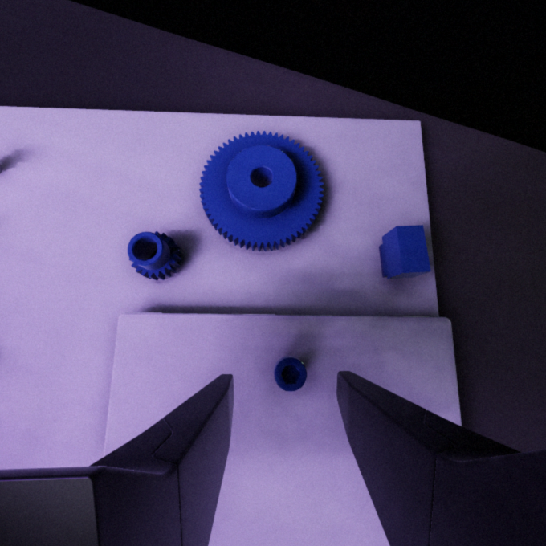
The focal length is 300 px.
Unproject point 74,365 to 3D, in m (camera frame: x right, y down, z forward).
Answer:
(-0.093, 0.043, 0.142)

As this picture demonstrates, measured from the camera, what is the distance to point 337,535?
0.401ft

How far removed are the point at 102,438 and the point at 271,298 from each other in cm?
9.9

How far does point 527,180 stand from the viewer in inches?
6.91

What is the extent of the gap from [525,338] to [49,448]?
23.6 cm

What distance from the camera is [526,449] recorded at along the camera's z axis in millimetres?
149

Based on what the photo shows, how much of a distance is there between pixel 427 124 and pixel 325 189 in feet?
0.260

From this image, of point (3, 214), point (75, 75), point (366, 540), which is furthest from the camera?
point (75, 75)

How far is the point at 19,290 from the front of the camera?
0.147 meters

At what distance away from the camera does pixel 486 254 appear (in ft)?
0.546

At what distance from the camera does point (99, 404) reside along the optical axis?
140mm

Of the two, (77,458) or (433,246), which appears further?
(433,246)

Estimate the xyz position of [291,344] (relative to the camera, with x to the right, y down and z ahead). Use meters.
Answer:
(0.008, 0.031, 0.134)

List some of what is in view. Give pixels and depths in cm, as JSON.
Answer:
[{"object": "small blue fastener", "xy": [293, 374], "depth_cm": 12.3}]

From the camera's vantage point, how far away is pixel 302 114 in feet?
0.582

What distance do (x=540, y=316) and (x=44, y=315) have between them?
252 millimetres

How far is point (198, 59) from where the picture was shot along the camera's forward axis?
18.2cm

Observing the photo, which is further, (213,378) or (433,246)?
(433,246)
